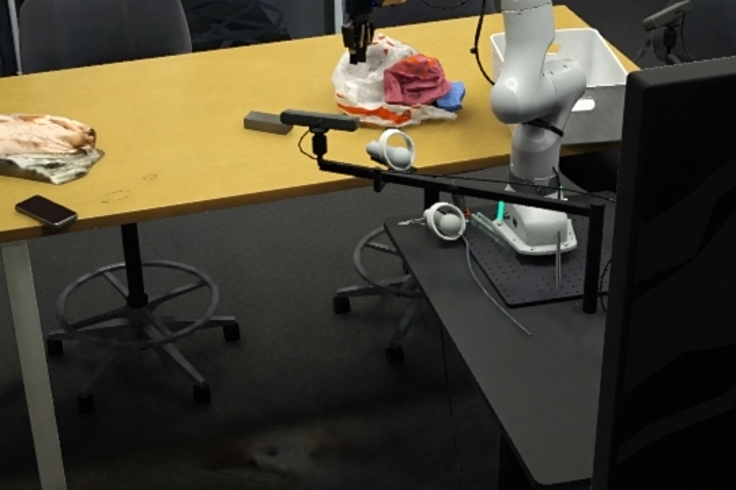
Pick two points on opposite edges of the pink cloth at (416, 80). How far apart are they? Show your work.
Actual size ≈ 16.6 cm
Opposite edges: (383, 85), (444, 76)
Size in pixels = √((444 - 383)² + (85 - 76)²) = 62 px
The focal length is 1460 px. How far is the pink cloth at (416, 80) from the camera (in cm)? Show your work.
Depth = focal length · actual size / size in pixels = 1460 · 16.6 / 62 = 390.9 cm
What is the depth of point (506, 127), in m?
3.750
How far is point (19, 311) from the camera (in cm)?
346.5
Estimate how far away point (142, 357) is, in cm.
469.4
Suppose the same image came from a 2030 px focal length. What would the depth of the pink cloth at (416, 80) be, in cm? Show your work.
Depth = focal length · actual size / size in pixels = 2030 · 16.6 / 62 = 543.5 cm
